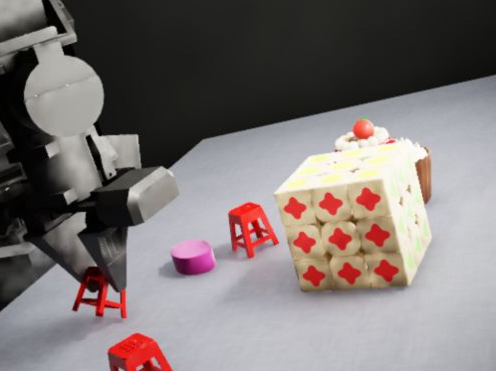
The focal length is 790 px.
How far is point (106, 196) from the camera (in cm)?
61.3
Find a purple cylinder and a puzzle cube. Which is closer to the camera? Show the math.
Purple cylinder: pixel (201, 255), depth ≈ 73.1 cm
Puzzle cube: pixel (337, 230), depth ≈ 59.6 cm
Compare the depths: 59.6 < 73.1
Closer: puzzle cube
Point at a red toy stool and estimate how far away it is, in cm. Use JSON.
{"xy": [93, 273], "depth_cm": 68.7}
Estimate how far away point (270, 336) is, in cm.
57.9
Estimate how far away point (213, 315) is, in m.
0.643
